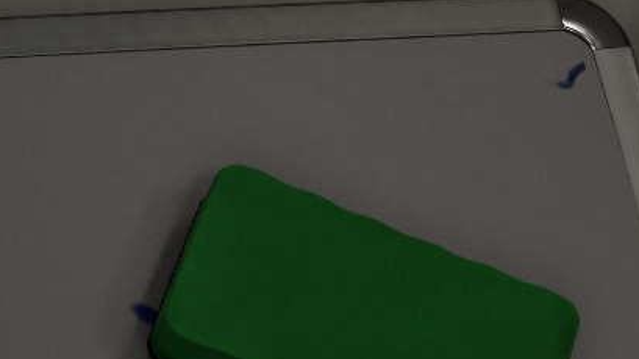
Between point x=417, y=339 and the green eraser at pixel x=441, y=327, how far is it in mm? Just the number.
8
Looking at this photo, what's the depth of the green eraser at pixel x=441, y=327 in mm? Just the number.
746
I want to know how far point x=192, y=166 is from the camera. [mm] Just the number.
777
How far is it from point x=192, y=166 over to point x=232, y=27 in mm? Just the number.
47
